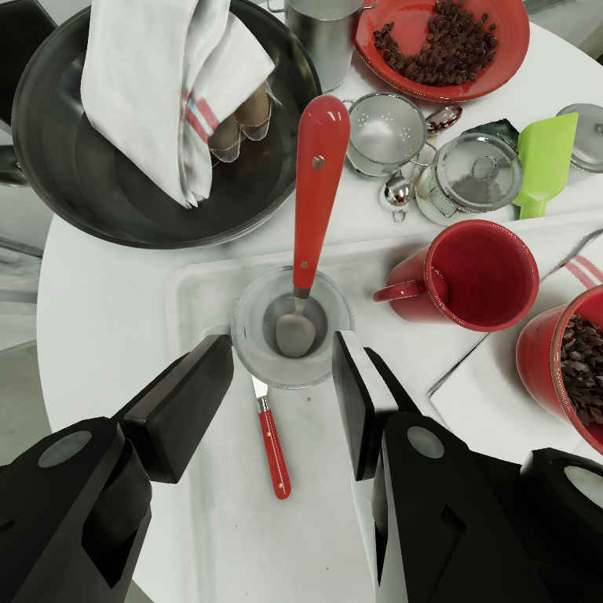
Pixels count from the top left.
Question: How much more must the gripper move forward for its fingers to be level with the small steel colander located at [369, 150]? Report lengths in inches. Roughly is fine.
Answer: 9 in.

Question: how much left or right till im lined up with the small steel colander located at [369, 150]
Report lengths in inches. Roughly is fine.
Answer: 4 in to the right.

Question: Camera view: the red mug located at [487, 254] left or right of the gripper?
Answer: Right.

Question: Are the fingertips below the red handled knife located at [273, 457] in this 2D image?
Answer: No.

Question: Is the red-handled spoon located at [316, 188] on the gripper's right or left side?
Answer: Right.

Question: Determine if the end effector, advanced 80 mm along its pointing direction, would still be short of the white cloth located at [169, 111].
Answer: Yes.

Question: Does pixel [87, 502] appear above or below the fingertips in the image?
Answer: Below.

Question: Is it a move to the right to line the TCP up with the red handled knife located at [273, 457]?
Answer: No.

